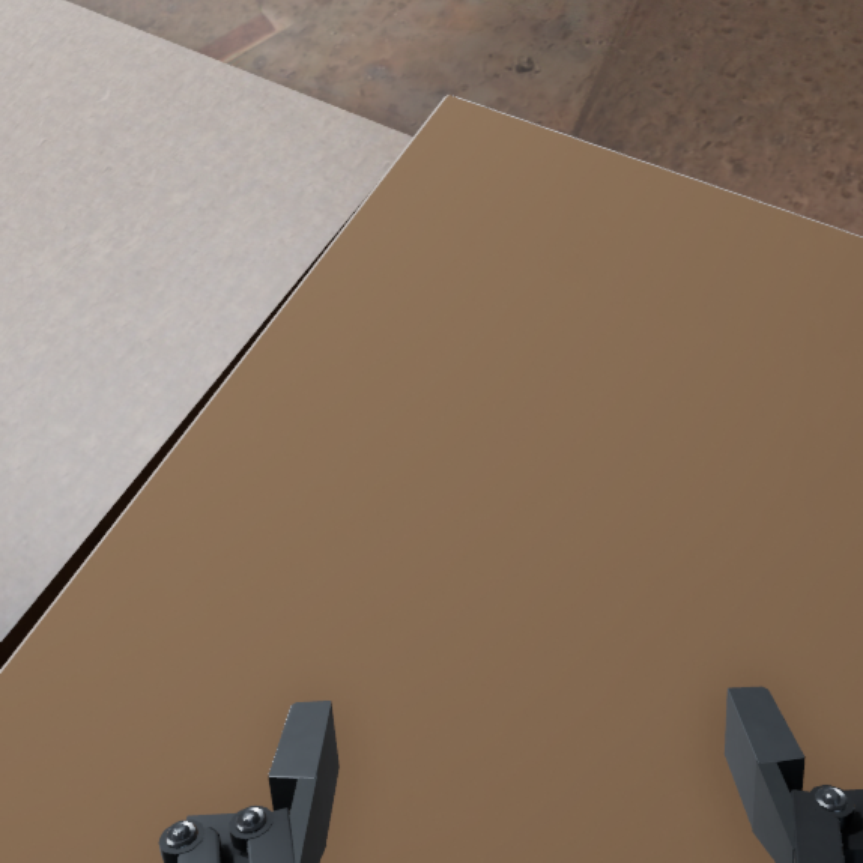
Left or right of the gripper: pixel (753, 363)? Reply in plain English.
For alignment with pixel (753, 363), the direction of travel is right.
need to line up on pixel (561, 221), how much each way
Use m. Reply in plain English.
To aim the arm at pixel (561, 221), jog it 0.018 m to the right and 0.070 m up.
Should the gripper go up or down in the onboard camera view so it's aimed squarely at pixel (753, 363)? Reply in plain English.
Judging by the wrist camera, the tool tip reaches alignment with pixel (753, 363) by moving up.
How far away along the pointing direction is pixel (561, 221) from the gripper fingertips, in m? Reply in plain English.
Measured along the approach axis, the fingertips are short of pixel (561, 221) by 0.142 m.
